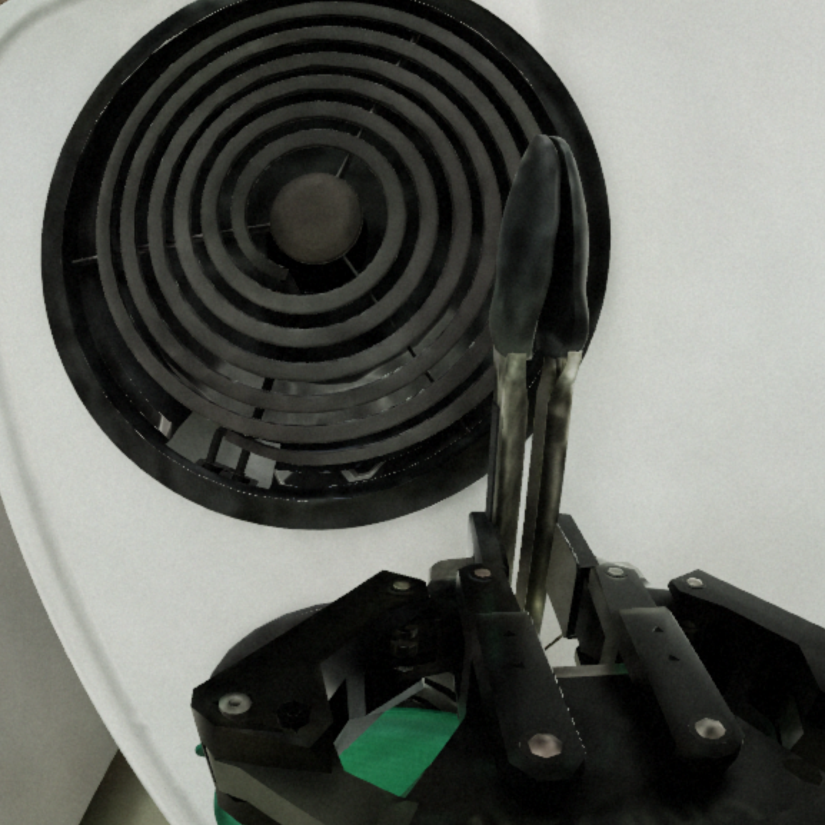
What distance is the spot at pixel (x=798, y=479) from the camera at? Roughly 25.0 cm from the viewpoint.
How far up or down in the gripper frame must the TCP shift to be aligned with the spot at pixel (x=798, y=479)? The TCP, moving up or down in the gripper's own frame to center on the spot at pixel (x=798, y=479), needs to go 1.3 cm down.
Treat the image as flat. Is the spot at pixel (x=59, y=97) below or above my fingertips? In the image, the spot at pixel (x=59, y=97) is above the fingertips.
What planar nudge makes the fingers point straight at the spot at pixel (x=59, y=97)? The offset is 19.4 cm to the left and 17.5 cm up.
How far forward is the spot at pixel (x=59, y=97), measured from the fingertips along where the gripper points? It's 6.2 cm.
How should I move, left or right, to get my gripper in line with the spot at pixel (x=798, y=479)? From what I can see, right.
